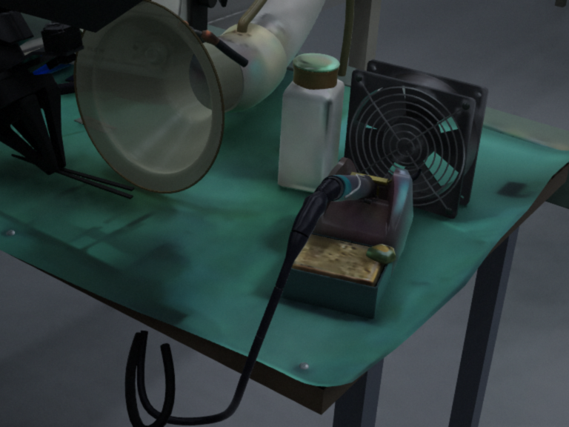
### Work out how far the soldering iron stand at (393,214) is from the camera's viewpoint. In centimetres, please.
78.5 cm

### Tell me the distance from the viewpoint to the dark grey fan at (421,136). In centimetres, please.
87.8 cm

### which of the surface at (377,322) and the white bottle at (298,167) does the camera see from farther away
the white bottle at (298,167)

